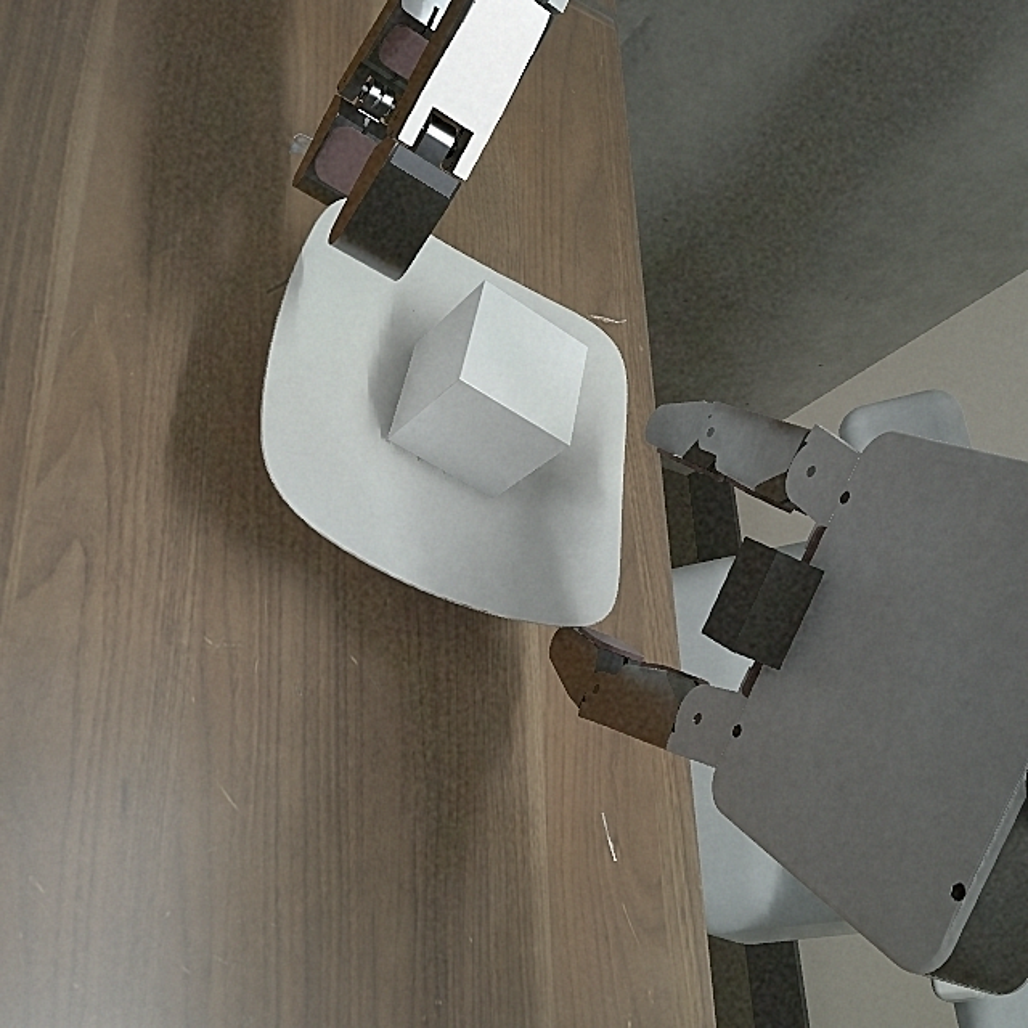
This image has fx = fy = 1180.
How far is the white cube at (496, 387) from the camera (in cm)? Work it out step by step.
Physical size ≈ 9.1 cm
Opposite edges: (444, 470), (542, 316)
Size in pixels = √((542 − 444)² + (470 − 316)²) = 183 px
Depth = focal length × physical size ÷ size in pixels = 1180 × 9.1 ÷ 183 = 58.7 cm
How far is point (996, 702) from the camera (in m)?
0.346
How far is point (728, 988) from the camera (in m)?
1.759
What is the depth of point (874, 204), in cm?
152.8
